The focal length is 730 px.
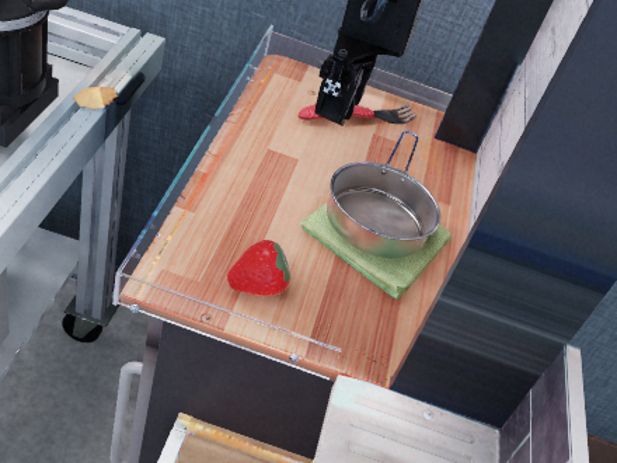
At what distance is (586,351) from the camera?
106.5 centimetres

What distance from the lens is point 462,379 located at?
48.8 centimetres

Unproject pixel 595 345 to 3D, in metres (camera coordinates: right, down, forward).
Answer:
(0.412, 0.164, 1.054)

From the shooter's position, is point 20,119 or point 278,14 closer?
point 20,119

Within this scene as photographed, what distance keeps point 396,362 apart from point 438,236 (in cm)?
14.7

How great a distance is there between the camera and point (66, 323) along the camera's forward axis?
3.625ft

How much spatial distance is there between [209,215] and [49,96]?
19.9 cm

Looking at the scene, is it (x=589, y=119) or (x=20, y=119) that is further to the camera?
(x=20, y=119)

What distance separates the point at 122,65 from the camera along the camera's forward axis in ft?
2.425

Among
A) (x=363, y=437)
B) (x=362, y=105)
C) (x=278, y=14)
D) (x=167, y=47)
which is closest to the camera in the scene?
(x=363, y=437)

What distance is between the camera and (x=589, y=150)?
0.363 metres

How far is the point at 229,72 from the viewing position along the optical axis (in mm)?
910

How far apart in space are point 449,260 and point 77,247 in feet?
1.941

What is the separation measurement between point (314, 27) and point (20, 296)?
0.503m

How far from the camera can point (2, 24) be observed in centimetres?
54.7

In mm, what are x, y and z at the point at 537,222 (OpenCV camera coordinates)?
(124, -5, 396)

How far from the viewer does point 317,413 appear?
0.551 m
